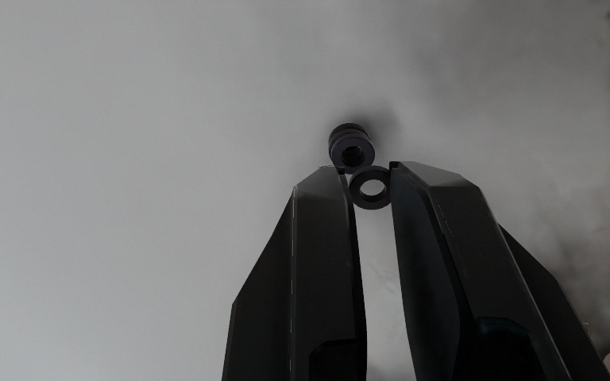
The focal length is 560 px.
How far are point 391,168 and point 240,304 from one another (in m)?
0.047

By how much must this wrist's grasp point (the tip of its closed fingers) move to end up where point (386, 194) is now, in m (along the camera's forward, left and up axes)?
(-0.001, -0.003, -0.004)

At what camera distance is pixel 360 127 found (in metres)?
0.124

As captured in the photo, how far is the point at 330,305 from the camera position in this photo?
0.201 feet

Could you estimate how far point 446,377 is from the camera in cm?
6.6

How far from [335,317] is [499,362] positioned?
0.018 meters

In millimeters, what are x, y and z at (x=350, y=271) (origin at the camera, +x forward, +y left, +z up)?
(66, -5, -10)

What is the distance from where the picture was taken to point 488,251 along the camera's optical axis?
0.066 metres

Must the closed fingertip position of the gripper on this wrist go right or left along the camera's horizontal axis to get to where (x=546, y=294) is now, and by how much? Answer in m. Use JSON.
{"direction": "right", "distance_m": 0.017}

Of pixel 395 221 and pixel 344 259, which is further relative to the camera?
pixel 395 221

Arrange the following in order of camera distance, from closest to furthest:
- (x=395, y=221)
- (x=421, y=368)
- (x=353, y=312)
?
1. (x=353, y=312)
2. (x=421, y=368)
3. (x=395, y=221)

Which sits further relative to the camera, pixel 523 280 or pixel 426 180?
pixel 426 180

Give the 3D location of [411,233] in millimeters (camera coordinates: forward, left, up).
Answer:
(86, -16, -7)

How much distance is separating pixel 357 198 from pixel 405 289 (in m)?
0.023

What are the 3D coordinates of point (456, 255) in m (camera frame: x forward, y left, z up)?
(0.066, -0.018, -0.008)

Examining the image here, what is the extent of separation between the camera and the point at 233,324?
0.068 m

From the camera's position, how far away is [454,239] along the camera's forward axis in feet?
0.224

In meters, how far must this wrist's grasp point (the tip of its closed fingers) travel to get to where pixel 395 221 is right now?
0.013

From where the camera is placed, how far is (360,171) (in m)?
0.107

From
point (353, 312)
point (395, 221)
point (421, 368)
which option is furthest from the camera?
point (395, 221)

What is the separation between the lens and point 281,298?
0.232ft

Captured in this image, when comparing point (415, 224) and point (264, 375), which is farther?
point (415, 224)

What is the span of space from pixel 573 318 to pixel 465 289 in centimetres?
1.5

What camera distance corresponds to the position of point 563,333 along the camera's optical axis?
64mm
